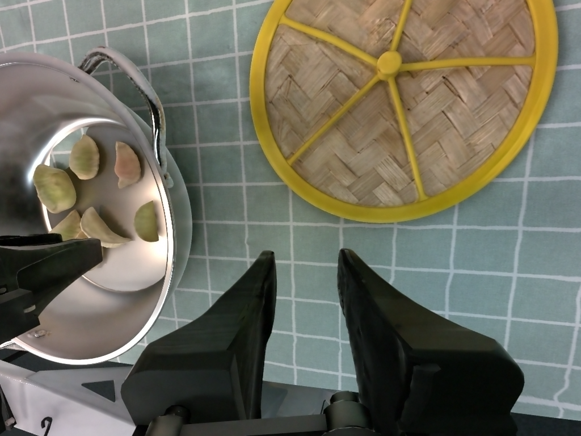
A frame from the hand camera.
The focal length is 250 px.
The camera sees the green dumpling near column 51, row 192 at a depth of 0.281 m.
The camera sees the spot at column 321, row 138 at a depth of 0.204 m.
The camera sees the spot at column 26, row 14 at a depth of 0.277 m.
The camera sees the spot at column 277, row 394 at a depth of 0.475 m.
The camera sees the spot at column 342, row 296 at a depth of 0.104 m.
